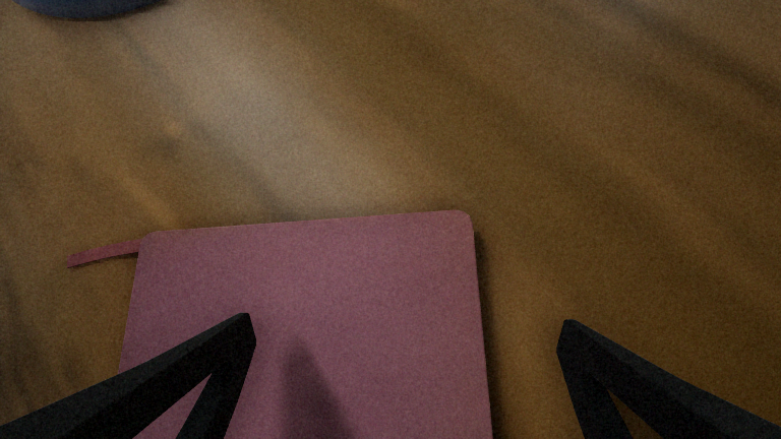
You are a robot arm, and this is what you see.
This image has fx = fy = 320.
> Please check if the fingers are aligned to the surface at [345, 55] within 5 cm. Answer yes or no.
no
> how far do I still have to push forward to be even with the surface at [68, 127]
about 9.7 cm
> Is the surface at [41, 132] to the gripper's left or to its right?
left
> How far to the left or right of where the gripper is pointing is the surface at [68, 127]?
left 19.1 cm
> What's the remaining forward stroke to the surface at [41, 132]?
about 9.7 cm
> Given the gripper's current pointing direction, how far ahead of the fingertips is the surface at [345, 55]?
about 10.7 cm
